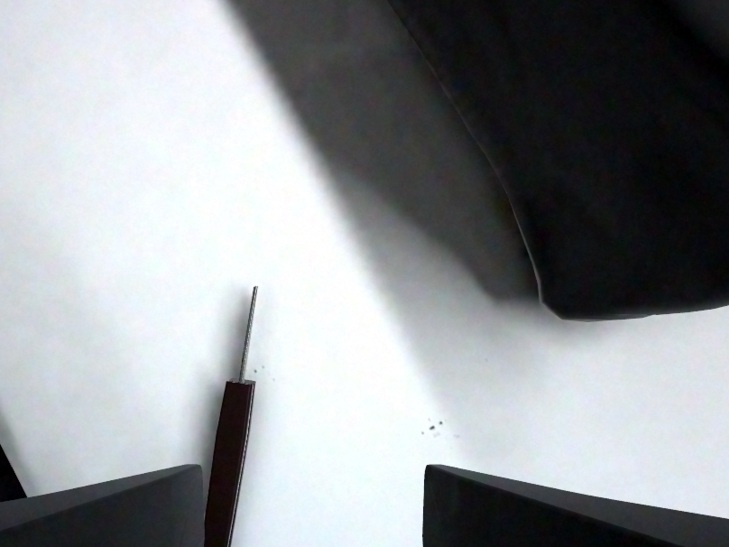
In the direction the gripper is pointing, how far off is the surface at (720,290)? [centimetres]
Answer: 3.9 cm
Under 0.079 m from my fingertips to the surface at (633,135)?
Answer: No
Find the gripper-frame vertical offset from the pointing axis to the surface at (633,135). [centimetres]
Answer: Up: 6.4 cm
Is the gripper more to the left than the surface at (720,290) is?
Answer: Yes
